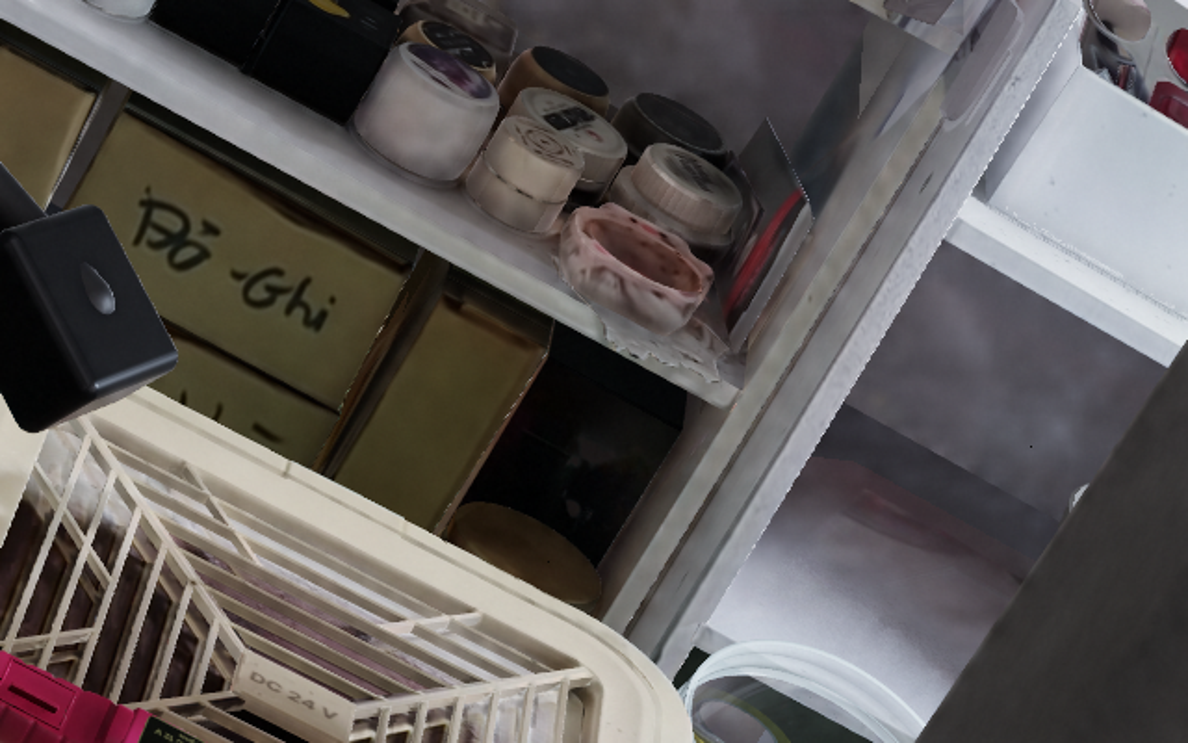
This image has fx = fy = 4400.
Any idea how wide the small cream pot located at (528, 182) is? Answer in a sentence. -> The small cream pot located at (528, 182) has a width of 0.03m.
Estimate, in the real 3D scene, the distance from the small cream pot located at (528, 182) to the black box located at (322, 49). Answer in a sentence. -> Measured in 3D, the distance from the small cream pot located at (528, 182) to the black box located at (322, 49) is 0.07m.
